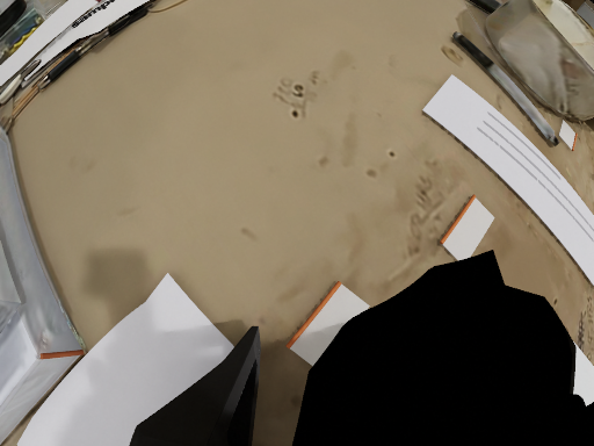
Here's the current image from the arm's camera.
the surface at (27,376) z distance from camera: 91 mm.
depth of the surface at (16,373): 87 mm.
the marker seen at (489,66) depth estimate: 184 mm.
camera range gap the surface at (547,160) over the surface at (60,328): 41 mm.
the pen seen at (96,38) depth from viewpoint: 196 mm.
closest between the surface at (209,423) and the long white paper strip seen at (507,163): The surface at (209,423).
